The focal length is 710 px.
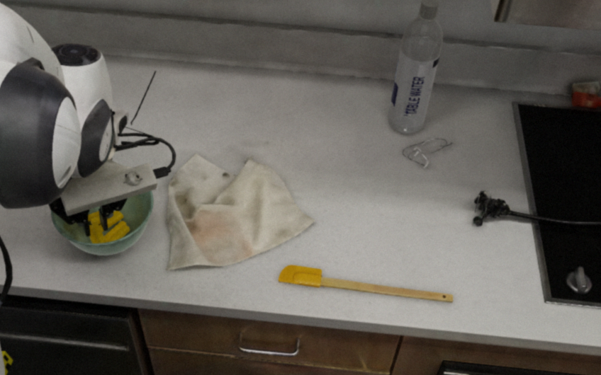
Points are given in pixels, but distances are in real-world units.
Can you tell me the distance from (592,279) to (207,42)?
2.931 feet

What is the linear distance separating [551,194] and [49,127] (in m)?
1.070

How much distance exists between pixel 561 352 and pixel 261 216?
1.796 ft

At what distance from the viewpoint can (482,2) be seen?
4.637ft

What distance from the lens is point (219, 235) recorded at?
1240 mm

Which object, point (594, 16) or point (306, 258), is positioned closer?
point (594, 16)

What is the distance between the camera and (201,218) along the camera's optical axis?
1.243 meters

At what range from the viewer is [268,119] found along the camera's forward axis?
144.7 cm

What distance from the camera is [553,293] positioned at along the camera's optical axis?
3.927ft

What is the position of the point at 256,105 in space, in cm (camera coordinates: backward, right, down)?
(-147.2, -9.1, -17.0)

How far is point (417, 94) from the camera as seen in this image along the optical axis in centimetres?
134.4

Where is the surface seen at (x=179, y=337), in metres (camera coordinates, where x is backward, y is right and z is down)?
(-1.284, -0.220, 0.272)

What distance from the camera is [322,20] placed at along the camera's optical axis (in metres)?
1.477

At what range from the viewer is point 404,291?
118.3 centimetres

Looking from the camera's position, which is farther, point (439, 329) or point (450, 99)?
point (450, 99)

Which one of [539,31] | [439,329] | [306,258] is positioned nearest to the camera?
[439,329]

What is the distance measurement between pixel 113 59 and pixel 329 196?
0.596 meters
